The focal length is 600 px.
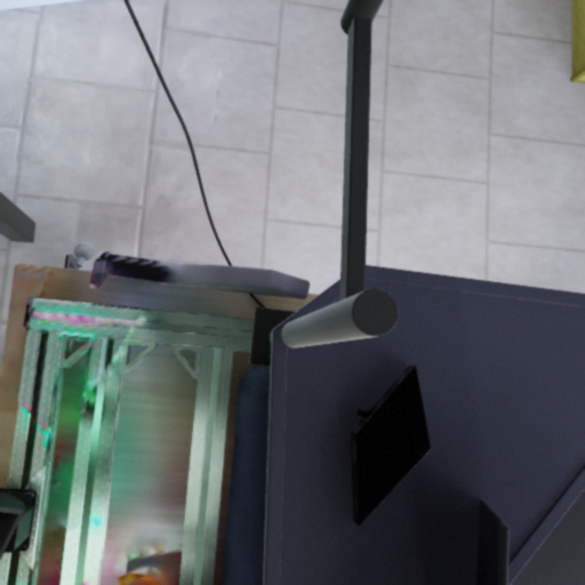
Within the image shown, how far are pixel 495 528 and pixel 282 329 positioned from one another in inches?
11.14

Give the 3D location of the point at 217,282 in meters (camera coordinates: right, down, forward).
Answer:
(-0.091, -0.012, 0.726)

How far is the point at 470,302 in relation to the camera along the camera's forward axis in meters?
0.68

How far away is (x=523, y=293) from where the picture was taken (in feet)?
2.25

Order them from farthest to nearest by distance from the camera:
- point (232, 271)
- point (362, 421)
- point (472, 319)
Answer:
point (232, 271) > point (472, 319) > point (362, 421)

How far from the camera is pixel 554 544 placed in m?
0.80

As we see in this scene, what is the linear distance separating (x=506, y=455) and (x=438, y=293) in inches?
7.69

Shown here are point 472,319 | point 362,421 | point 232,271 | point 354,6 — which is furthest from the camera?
point 232,271

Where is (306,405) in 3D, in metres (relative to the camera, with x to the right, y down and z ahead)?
(0.015, 0.120, 0.636)

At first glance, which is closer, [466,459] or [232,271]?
[466,459]

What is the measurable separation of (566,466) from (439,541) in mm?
170

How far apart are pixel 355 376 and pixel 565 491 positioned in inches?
10.66

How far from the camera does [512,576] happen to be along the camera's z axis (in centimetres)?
64.6

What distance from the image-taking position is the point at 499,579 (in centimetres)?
54.2

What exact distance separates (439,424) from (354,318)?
1.156 ft

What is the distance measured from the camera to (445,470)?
2.139ft

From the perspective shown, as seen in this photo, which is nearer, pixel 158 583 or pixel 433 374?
pixel 433 374

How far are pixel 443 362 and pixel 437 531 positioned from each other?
18.1cm

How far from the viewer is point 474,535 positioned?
25.54 inches

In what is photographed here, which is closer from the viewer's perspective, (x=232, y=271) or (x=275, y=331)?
(x=275, y=331)

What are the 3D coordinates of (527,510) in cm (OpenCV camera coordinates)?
(26.0, 24.1, 66.1)

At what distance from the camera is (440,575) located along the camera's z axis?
63.8 centimetres

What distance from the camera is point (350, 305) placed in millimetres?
362
